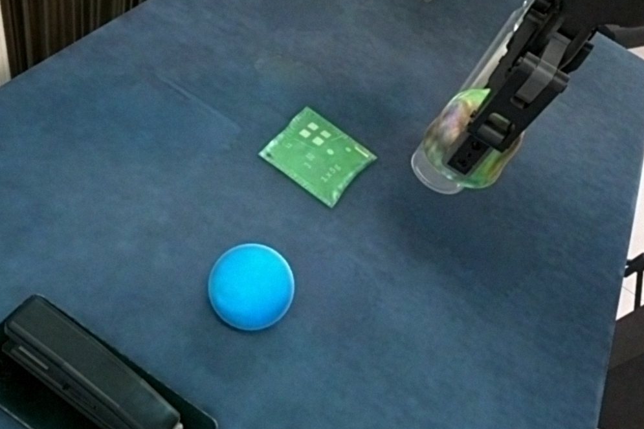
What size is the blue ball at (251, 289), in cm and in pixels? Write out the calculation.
Real span ~ 6.2 cm
Edge pixels: (251, 243), (251, 330)
Span in pixels = 330 - 243 = 87 px
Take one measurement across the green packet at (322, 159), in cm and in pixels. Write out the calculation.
Real span ~ 8.5 cm
Edge pixels: (283, 130), (351, 180)
Span in pixels = sqrt((351 - 283)**2 + (180 - 130)**2) = 84 px
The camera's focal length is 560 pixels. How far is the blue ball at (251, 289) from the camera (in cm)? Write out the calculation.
Depth = focal length * real span / span in pixels = 560 * 6.2 / 87 = 39.9 cm
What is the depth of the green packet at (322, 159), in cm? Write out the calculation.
Depth = focal length * real span / span in pixels = 560 * 8.5 / 84 = 56.7 cm
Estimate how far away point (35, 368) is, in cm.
34.5
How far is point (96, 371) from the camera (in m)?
0.32
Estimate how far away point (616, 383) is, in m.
0.80
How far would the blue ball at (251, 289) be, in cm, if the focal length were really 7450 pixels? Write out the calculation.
Depth = focal length * real span / span in pixels = 7450 * 6.2 / 87 = 530.9 cm
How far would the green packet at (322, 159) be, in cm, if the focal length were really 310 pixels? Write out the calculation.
Depth = focal length * real span / span in pixels = 310 * 8.5 / 84 = 31.4 cm
